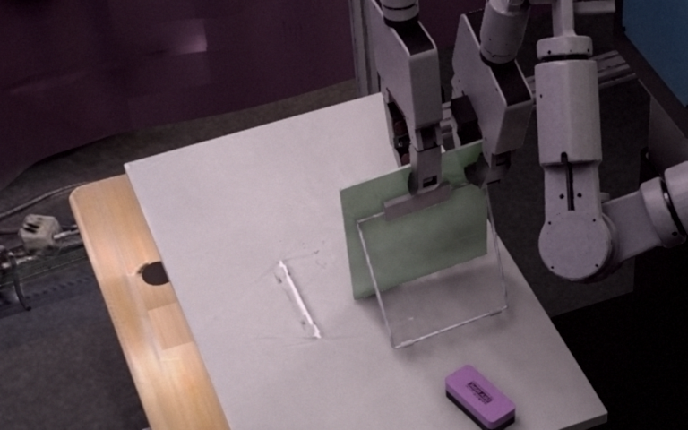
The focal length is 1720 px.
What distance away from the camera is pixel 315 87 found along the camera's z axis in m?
3.993

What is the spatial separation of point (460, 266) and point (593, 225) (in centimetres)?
63.8

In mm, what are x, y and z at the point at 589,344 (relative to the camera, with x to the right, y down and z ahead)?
(429, 226, 2999)

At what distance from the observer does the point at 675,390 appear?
2.750 metres

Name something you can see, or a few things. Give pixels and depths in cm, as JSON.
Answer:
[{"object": "whiteboard eraser", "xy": [468, 396], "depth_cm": 240.4}]

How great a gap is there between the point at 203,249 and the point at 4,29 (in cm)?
114.9

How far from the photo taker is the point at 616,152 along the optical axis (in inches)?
147.94

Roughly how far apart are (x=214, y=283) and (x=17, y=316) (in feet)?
3.280

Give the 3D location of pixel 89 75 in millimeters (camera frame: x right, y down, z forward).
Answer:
(-565, -309, 3814)

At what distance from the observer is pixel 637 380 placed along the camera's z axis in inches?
112.81

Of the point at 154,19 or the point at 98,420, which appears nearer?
the point at 98,420

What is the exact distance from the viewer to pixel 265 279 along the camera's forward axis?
8.692 ft

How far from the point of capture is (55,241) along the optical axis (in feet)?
11.753

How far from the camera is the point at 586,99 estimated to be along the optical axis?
2.006 m

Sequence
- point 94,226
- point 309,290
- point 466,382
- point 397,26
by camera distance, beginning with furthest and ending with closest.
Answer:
point 94,226 > point 309,290 > point 466,382 > point 397,26

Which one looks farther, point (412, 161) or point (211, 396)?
point (211, 396)

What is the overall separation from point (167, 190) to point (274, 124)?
0.757 feet

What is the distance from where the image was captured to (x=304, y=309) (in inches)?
102.22
